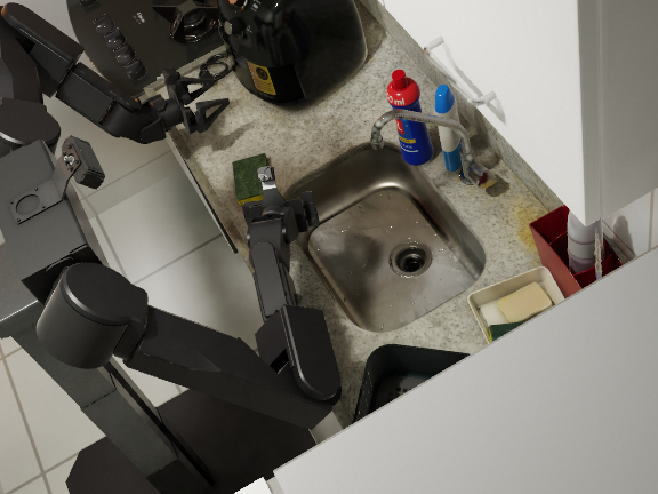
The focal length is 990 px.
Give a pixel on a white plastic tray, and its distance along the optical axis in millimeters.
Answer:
(478,301), 1786 millimeters

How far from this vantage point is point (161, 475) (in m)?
2.091

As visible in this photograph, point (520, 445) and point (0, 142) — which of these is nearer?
point (520, 445)

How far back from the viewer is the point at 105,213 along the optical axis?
3.348m

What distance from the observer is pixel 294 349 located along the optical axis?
1553 mm

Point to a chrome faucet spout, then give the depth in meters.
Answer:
(416, 116), 1.774 meters

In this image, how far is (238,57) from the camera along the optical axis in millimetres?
2215

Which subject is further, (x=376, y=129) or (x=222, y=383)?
(x=376, y=129)

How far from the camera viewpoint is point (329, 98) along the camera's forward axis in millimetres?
2180

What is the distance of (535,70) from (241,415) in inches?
71.58

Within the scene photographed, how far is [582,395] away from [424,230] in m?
1.268

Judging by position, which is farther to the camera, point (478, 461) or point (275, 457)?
point (275, 457)

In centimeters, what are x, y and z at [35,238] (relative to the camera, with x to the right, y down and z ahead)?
(-43.9, -1.3, 147.5)

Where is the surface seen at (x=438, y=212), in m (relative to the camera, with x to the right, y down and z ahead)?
(0.229, -0.073, 2.087)

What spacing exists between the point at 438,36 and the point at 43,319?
2.417ft

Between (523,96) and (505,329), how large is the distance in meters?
0.894

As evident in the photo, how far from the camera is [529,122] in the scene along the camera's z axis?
90.1 centimetres

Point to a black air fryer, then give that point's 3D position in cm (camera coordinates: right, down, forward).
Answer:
(317, 30), at (-2.5, -44.9, 205.2)

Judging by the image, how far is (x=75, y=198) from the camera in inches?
63.48

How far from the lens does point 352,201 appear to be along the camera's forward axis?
7.145ft
